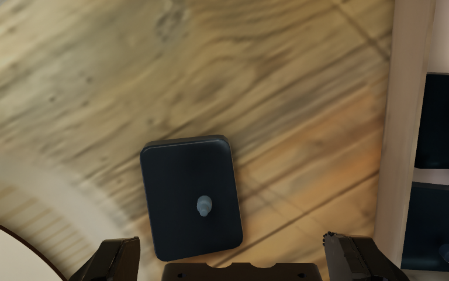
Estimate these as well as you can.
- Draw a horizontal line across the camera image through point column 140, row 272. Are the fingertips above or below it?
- Above
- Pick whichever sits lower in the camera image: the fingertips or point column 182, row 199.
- The fingertips
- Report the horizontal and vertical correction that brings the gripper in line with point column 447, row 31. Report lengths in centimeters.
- Right: 10.6 cm, up: 7.7 cm
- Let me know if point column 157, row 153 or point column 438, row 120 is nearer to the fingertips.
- Point column 157, row 153
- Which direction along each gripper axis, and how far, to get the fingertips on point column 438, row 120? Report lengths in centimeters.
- Right: 10.1 cm, up: 3.5 cm, forward: 6.2 cm
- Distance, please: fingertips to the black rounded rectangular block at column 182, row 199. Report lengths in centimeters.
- 6.8 cm
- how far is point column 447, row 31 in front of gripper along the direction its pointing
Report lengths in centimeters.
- 7.4 cm
